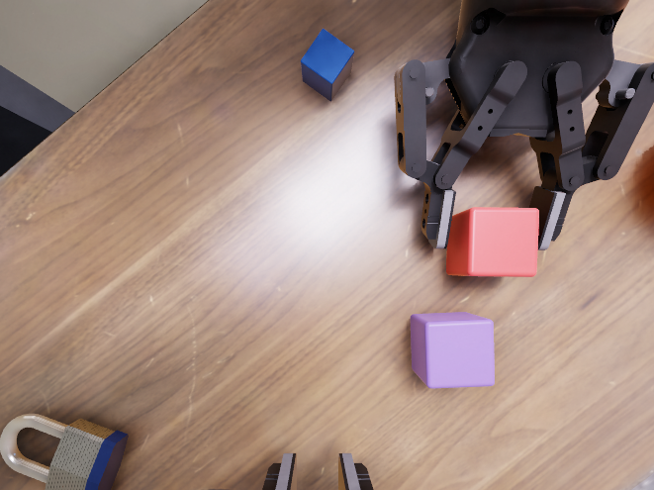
the small blue cube ahead of fingertips along the gripper's pointing direction: 0.045 m
left/right shift for the small blue cube: 0.007 m right
end-effector offset to the purple block at pixel <443, 349>: 0.076 m right; 0.061 m up; 0.031 m forward
lateral correction for the red block at pixel <496, 229>: Right
horizontal and vertical TCP correction for the spot at <359, 35>: 0.030 m right; 0.272 m up
vertical TCP jog to the red block at pixel <496, 229> in wrist frame: 0.133 m up
